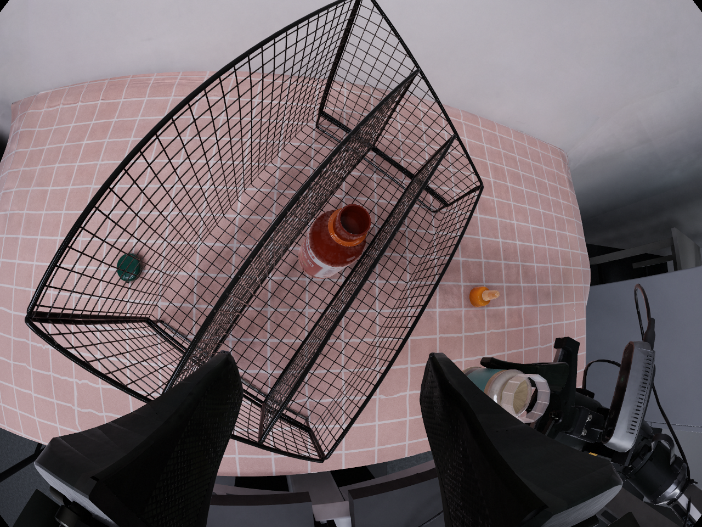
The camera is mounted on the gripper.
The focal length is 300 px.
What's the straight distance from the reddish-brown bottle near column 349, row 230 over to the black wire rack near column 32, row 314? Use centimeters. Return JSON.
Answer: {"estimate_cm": 21.8}
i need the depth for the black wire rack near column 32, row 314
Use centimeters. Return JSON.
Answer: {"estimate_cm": 9.0}
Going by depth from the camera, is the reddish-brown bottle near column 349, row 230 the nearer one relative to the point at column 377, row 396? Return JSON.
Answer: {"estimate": true}
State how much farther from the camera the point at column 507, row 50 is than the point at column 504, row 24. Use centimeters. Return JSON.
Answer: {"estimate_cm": 5.1}
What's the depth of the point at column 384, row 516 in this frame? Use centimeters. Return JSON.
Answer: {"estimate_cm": 30.6}
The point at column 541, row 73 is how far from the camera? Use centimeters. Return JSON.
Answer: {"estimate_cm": 37.6}
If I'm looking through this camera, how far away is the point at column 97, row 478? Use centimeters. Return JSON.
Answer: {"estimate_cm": 2.8}
